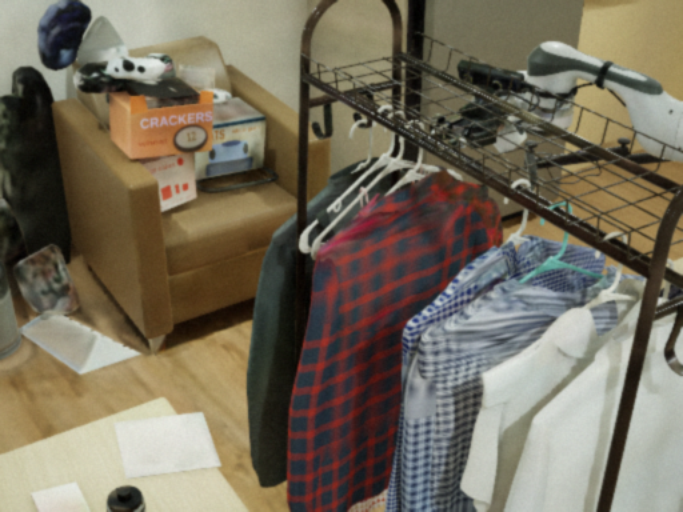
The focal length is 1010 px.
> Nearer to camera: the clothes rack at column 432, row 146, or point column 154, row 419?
The clothes rack at column 432, row 146
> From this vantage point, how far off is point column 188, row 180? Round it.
Approx. 3.5 m
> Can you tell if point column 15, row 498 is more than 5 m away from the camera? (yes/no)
No
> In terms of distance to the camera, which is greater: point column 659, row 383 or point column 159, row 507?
Point column 159, row 507
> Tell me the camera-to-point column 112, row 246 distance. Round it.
Approx. 3.6 m
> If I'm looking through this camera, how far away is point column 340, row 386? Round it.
Approx. 1.9 m
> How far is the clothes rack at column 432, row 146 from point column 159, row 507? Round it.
Approx. 1.2 m
